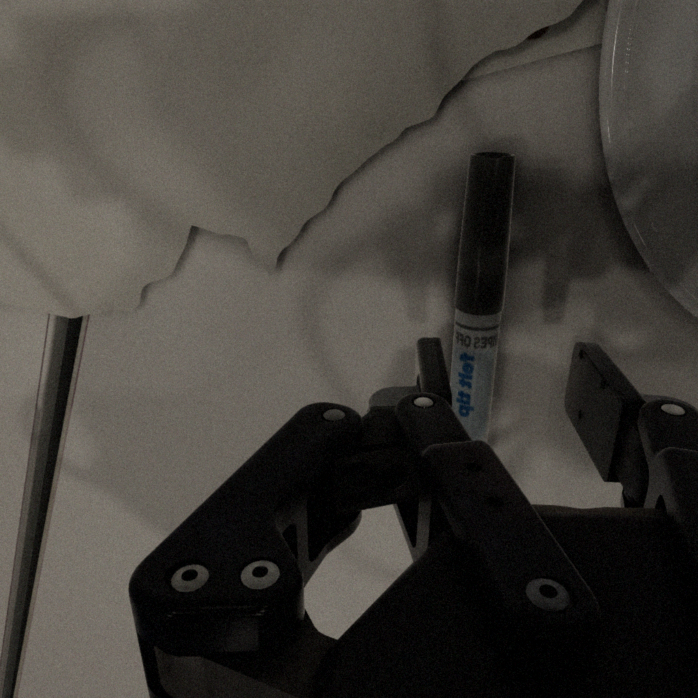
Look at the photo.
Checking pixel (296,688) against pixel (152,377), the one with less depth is pixel (296,688).
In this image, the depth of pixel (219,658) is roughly 0.080 m.
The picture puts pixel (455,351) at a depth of 0.189 m.
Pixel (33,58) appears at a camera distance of 0.165 m.
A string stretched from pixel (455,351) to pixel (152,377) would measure 0.107 m.
